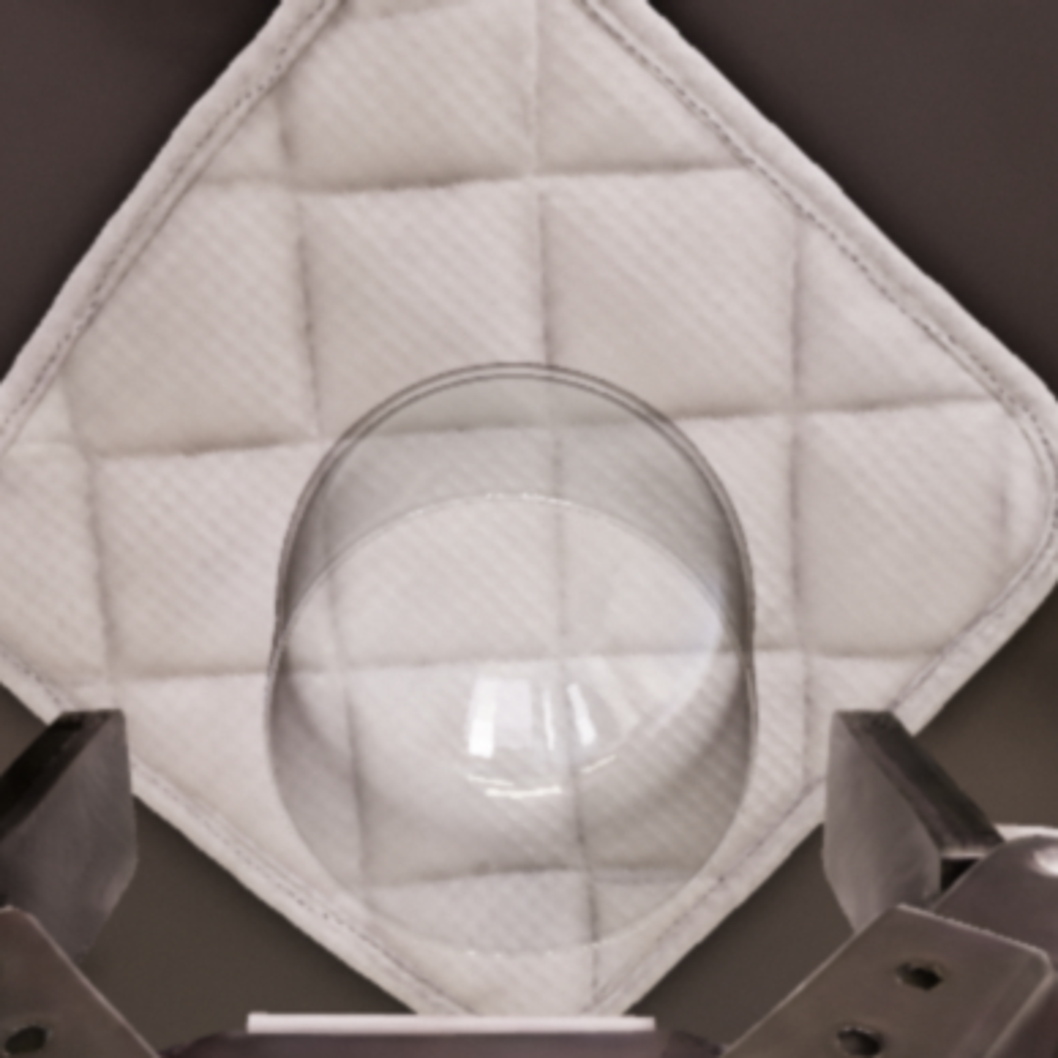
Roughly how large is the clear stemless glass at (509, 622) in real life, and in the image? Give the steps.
Physical size ≈ 9.9 cm
Edges: (509, 363), (509, 962)
Size in pixels = 962 - 363 = 599 px
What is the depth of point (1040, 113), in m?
0.26
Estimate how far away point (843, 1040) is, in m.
0.07
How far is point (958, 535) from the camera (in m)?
0.27
